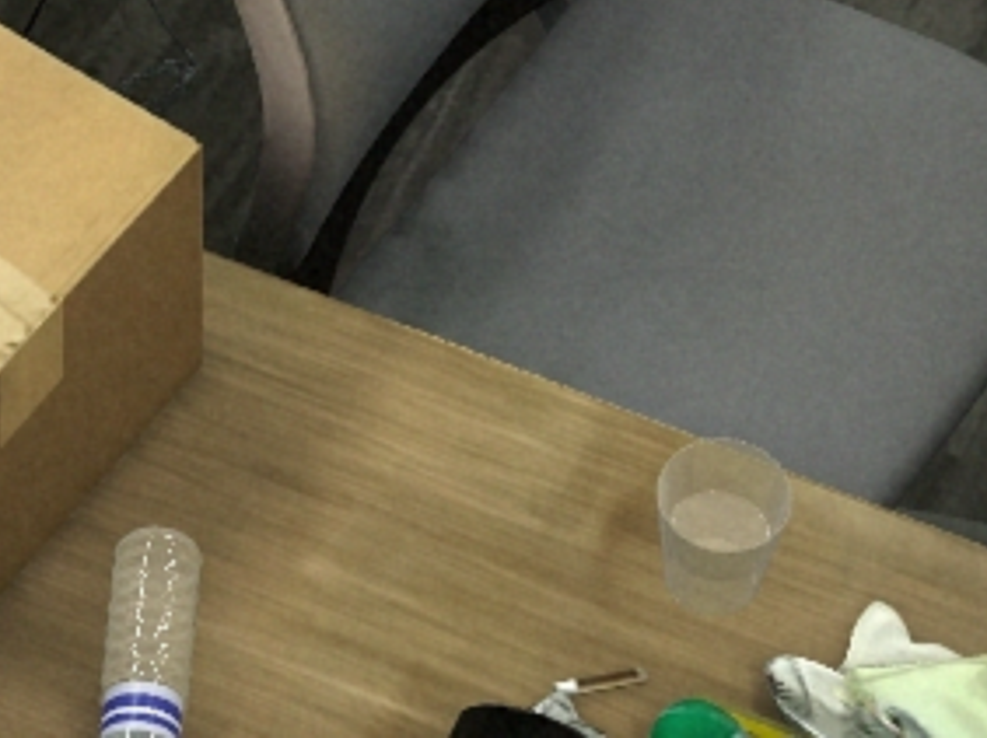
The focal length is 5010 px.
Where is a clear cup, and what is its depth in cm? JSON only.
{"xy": [719, 540], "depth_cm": 333.2}
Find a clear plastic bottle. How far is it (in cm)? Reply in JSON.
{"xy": [138, 711], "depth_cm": 324.9}
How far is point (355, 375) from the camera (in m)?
3.476
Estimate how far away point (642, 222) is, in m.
3.772
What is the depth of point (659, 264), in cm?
374.2
